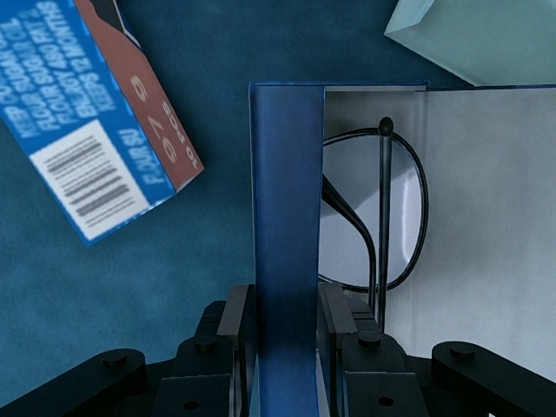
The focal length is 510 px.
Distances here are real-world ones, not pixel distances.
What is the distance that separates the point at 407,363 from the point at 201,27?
18.1 centimetres

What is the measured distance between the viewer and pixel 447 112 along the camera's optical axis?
0.167 metres

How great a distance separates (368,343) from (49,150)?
0.144 metres

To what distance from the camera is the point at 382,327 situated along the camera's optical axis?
0.543ft

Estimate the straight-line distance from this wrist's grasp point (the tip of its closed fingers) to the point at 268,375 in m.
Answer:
0.017

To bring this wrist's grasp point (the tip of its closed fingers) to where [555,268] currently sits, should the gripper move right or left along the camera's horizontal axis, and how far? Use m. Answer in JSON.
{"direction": "right", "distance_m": 0.094}

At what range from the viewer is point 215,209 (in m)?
0.252

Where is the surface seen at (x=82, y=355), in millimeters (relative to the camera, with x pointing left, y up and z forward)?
(102, -77, 268)

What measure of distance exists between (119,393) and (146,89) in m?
0.149

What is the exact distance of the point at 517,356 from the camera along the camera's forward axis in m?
0.185

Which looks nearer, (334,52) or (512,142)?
(512,142)

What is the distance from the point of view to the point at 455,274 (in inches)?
7.02

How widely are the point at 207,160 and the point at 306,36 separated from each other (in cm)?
7.4

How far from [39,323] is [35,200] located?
0.213 feet

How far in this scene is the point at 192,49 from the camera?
0.237 m

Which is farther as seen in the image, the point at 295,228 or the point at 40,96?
the point at 40,96

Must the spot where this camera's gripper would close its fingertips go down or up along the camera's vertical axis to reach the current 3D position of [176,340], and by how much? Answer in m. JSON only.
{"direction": "down", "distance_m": 0.035}

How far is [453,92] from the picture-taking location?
16.6cm

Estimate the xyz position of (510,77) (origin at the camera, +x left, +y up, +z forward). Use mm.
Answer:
(-108, 61, 238)

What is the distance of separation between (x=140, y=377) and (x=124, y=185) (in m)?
0.106

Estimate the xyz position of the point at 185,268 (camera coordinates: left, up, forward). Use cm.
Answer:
(4.7, -3.0, 25.9)

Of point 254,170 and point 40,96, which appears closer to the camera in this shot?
point 254,170

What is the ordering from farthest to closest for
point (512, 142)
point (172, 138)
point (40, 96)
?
point (172, 138) > point (40, 96) > point (512, 142)

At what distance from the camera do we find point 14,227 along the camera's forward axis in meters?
0.254

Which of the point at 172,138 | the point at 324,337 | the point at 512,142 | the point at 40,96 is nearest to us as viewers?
the point at 324,337

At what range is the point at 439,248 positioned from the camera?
0.176 metres

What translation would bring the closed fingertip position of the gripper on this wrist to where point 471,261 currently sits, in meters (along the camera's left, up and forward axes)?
(-0.064, 0.015, 0.027)
